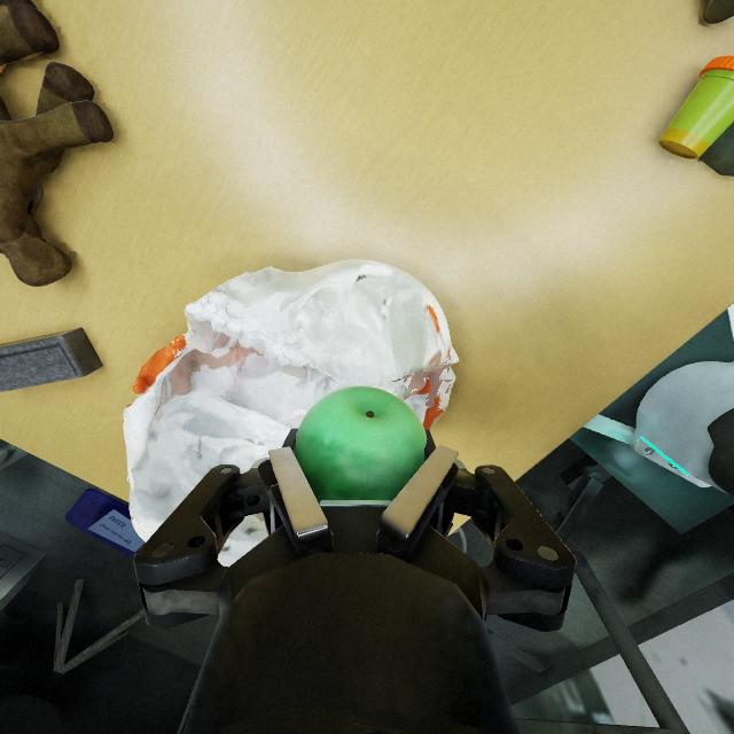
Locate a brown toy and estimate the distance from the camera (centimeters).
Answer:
(67, 91), 28.7 centimeters

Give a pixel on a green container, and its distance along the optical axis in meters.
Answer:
(700, 106), 0.274 meters

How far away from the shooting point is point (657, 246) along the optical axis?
34.7 cm

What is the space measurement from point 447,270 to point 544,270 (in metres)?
0.099

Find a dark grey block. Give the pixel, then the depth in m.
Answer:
(23,368), 0.388 m

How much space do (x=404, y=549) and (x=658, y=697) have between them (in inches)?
24.32

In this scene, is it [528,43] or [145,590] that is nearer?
[145,590]

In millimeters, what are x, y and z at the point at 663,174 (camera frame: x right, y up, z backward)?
(274, 177, -322)

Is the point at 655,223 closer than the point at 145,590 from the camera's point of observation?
No

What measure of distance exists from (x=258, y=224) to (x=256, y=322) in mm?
137

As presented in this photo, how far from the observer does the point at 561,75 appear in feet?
0.966

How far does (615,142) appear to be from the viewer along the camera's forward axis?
313 mm

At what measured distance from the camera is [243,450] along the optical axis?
456 millimetres

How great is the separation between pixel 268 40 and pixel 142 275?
25.0 cm

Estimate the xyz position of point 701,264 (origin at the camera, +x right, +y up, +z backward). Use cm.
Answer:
(33.8, 10.4, -35.3)

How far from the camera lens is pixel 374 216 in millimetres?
343

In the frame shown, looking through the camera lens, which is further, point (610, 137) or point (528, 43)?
point (610, 137)

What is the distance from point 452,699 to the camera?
58 mm

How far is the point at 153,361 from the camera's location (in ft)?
1.065

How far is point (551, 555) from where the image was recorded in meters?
0.111
